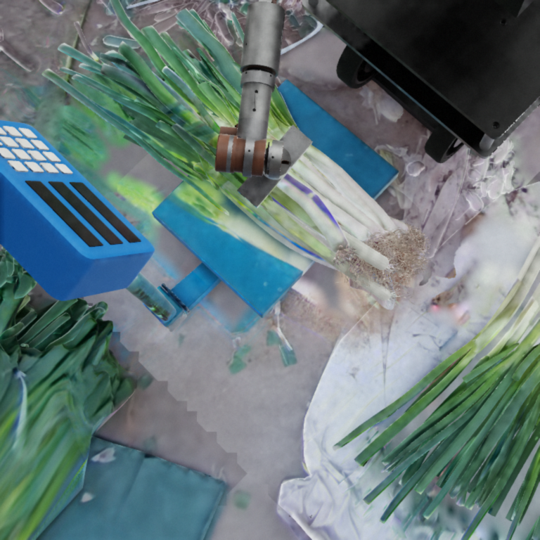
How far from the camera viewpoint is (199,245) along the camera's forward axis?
160.6 cm

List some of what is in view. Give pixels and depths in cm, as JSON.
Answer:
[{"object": "long leafy vegetable", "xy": [484, 449], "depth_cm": 149.0}, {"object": "green onion", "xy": [103, 112], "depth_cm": 161.1}, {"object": "leek", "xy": [172, 106], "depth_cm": 151.6}]

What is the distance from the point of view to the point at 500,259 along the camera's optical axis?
65.55 inches

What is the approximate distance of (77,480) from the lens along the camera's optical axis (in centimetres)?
151.0

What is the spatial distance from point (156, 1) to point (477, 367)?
1.121 m

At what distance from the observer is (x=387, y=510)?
1.458 meters

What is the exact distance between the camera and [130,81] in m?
1.570

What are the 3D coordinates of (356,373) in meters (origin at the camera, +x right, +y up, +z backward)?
(0.182, -0.215, -1.634)

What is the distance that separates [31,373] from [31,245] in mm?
671

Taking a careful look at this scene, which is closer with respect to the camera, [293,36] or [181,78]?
[181,78]

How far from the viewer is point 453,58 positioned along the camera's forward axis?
1.361 m

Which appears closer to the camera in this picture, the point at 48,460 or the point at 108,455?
the point at 48,460

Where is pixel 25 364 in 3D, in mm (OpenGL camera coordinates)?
(-459, -178, -1470)

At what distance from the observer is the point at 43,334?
1523 millimetres

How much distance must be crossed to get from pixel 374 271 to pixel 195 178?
445mm

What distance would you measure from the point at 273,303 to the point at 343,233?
0.246 meters

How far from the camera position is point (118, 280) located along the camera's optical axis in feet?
3.072

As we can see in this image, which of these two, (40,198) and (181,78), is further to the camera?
(181,78)
